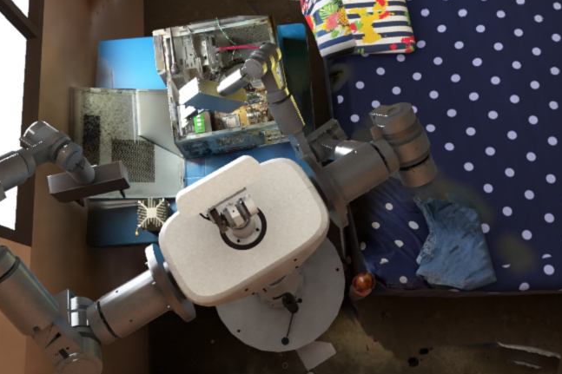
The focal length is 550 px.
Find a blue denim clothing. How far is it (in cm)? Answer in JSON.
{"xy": [444, 258], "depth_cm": 180.6}
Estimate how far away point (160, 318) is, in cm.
232.5
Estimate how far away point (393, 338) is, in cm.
228.0
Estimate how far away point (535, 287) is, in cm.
184.1
